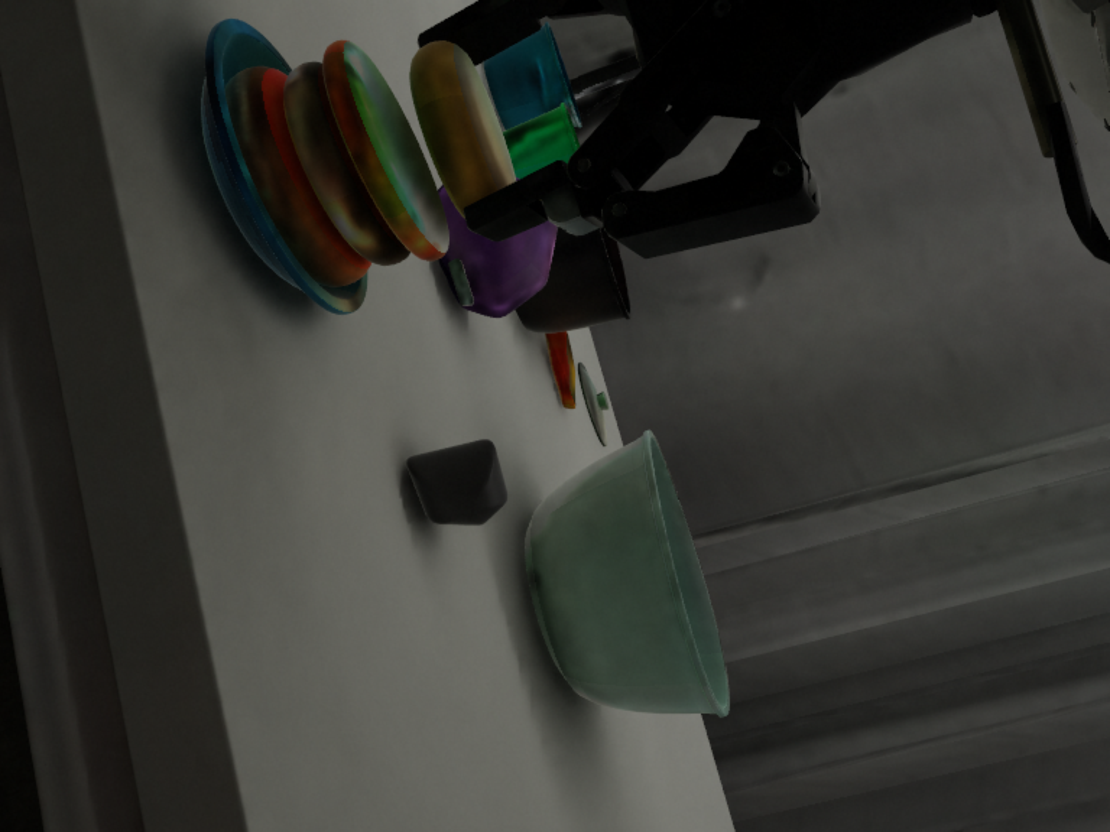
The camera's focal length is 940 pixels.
camera depth of the pale green lid: 94.3cm.
the dark grey toy at (448, 487) width (real): 3.3cm.
the round flattened disc at (373, 119) or the dark grey toy at (448, 487) farther away: The dark grey toy.
camera depth of the blue saucer: 29.5cm.
